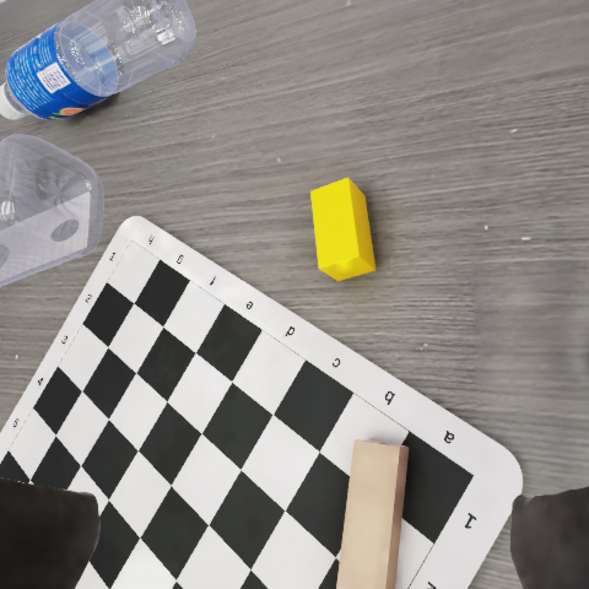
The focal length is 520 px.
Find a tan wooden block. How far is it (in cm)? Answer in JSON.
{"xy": [361, 552], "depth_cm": 24.6}
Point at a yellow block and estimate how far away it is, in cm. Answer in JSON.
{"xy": [345, 220], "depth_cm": 29.0}
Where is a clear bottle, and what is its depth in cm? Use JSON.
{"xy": [33, 86], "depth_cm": 43.0}
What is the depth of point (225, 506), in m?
0.302
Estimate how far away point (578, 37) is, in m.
0.285
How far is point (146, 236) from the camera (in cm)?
39.3
